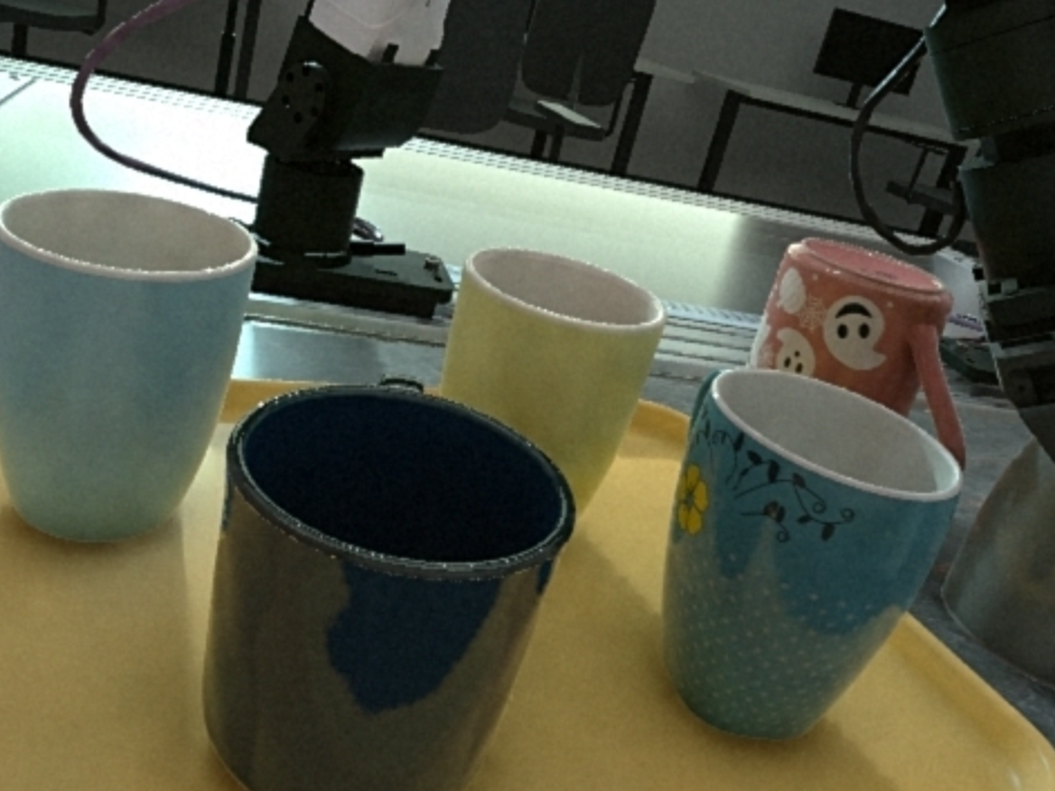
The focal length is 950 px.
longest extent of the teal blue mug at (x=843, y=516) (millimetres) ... 120
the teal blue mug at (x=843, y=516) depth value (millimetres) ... 264
